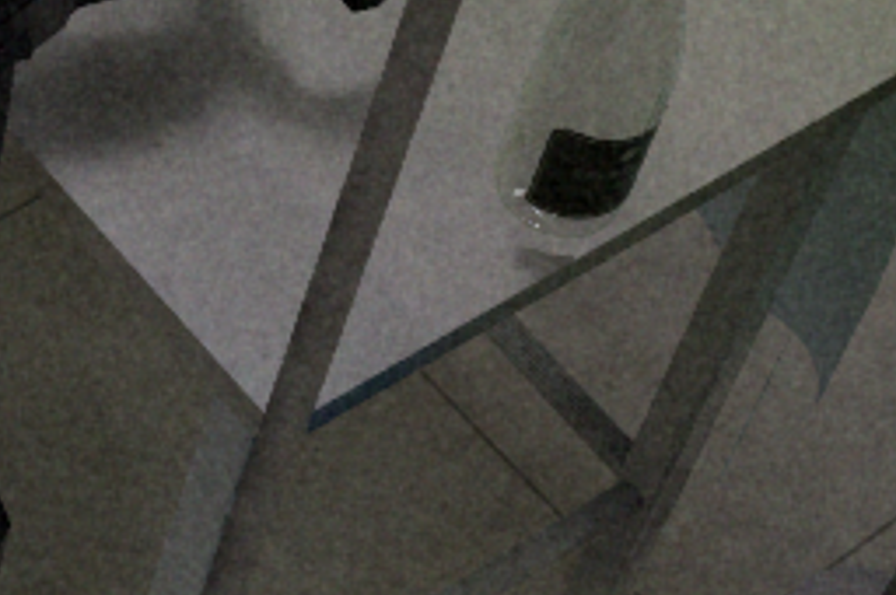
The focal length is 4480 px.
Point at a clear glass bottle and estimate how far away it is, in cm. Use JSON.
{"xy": [631, 78], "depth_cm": 243.8}
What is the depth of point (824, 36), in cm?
269.2
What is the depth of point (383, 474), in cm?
333.7
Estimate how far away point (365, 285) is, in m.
2.502
